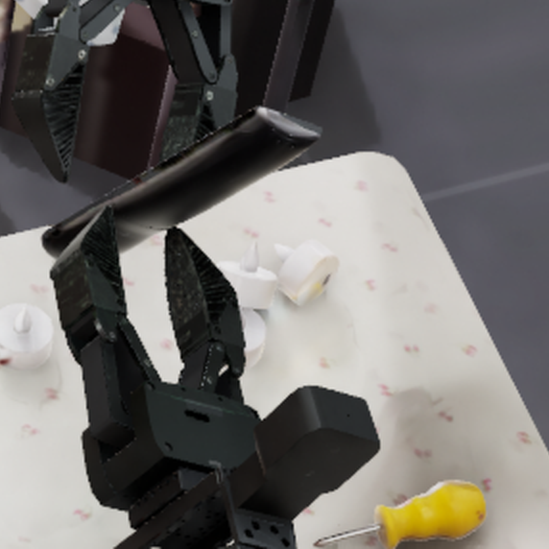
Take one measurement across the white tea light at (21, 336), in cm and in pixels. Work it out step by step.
Real size ≈ 4.1 cm
Edges: (21, 303), (21, 370)
Size in the image = 370 - 303 = 67 px
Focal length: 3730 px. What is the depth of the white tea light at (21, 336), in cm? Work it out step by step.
Depth = focal length · real size / size in the image = 3730 · 4.1 / 67 = 228.3 cm
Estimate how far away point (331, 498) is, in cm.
214.0
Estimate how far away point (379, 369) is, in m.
2.207
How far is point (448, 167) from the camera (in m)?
3.840
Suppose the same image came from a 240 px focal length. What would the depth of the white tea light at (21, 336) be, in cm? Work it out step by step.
Depth = focal length · real size / size in the image = 240 · 4.1 / 67 = 14.7 cm
